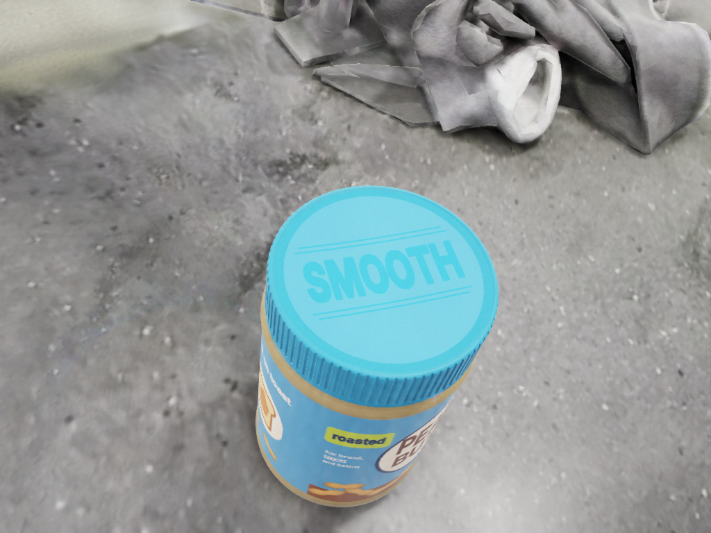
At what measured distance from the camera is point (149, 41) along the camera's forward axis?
448 mm

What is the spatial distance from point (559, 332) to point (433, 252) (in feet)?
0.548

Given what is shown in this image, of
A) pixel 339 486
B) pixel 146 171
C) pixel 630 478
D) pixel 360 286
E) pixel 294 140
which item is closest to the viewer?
pixel 360 286

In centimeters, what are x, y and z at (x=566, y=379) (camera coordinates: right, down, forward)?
(10.6, 5.7, 34.3)

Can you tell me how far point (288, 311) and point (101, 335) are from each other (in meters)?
0.161

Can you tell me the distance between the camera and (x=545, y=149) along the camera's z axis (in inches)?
17.32

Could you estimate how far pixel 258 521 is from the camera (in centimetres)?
28.4

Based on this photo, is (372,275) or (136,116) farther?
(136,116)

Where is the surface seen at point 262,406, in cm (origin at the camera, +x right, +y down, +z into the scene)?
(-3.5, 5.3, 26.0)

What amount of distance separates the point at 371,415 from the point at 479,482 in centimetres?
12.2

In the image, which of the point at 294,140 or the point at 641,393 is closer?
the point at 641,393

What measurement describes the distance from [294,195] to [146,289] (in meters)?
0.099

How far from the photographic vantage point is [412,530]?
29.0 centimetres

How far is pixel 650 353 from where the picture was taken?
359mm

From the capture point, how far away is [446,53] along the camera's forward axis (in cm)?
41.4

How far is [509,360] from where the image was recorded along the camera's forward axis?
34.5 centimetres

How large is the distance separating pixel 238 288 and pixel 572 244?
0.192 m

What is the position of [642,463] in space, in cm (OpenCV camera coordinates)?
(13.5, 9.2, 32.3)

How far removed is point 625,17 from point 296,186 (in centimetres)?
23.2

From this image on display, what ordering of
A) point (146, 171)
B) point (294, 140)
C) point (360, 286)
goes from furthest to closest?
point (294, 140) > point (146, 171) > point (360, 286)

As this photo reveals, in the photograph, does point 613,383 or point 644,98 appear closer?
point 613,383

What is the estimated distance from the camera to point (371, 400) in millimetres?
201

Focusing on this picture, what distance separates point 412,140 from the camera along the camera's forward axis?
0.428 metres
